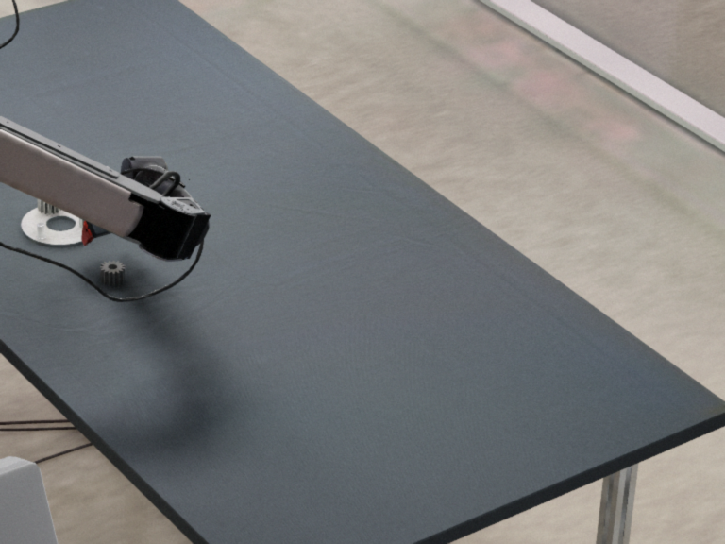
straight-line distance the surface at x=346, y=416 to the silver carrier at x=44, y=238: 0.7 m.
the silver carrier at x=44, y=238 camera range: 4.5 m.
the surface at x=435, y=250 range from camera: 4.6 m.
